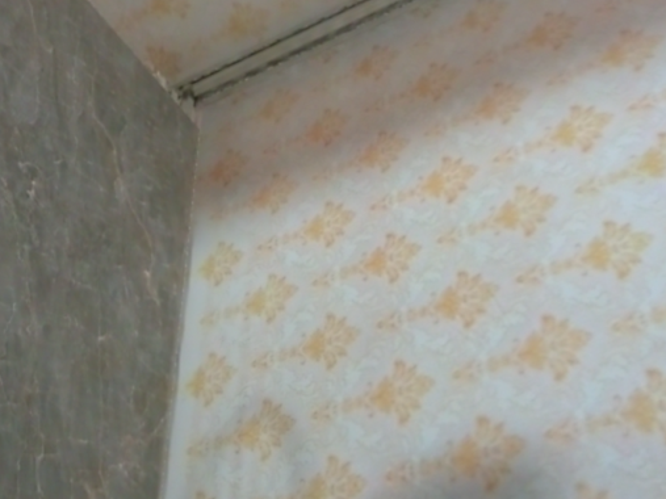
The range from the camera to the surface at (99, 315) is 0.889 m.
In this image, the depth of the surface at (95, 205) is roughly 0.941 m.
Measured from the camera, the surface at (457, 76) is 1.052 m away.
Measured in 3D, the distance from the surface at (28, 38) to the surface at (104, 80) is 0.116 m.
